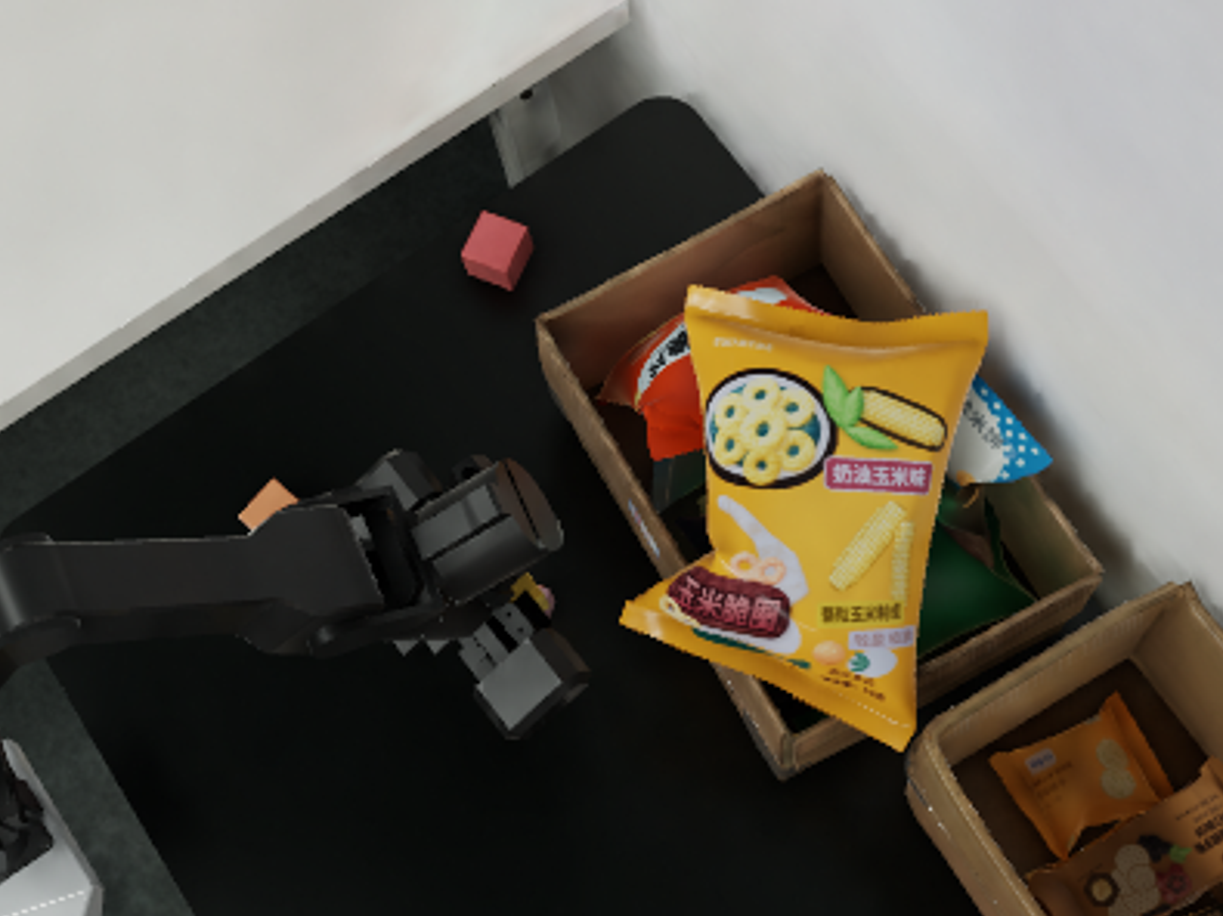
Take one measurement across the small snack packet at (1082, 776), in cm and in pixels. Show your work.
True span ≈ 8.4 cm
Edges: (1024, 810), (1145, 740)
Apparent span = √((1145 − 1024)² + (810 − 740)²) = 140 px
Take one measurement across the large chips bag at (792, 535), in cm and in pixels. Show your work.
True span ≈ 21.1 cm
Edges: (766, 680), (834, 315)
Apparent span = √((834 − 766)² + (680 − 315)²) = 371 px
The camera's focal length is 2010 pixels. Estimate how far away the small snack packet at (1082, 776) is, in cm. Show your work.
Depth = focal length × true span ÷ apparent span = 2010 × 8.4 ÷ 140 = 120.6 cm
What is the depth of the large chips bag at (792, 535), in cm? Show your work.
Depth = focal length × true span ÷ apparent span = 2010 × 21.1 ÷ 371 = 114.3 cm
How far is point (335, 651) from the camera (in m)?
1.059
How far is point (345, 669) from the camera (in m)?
1.350
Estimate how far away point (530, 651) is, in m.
1.171
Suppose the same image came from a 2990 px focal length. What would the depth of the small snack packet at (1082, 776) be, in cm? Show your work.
Depth = focal length × true span ÷ apparent span = 2990 × 8.4 ÷ 140 = 179.4 cm
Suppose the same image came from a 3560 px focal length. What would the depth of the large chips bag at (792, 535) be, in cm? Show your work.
Depth = focal length × true span ÷ apparent span = 3560 × 21.1 ÷ 371 = 202.5 cm
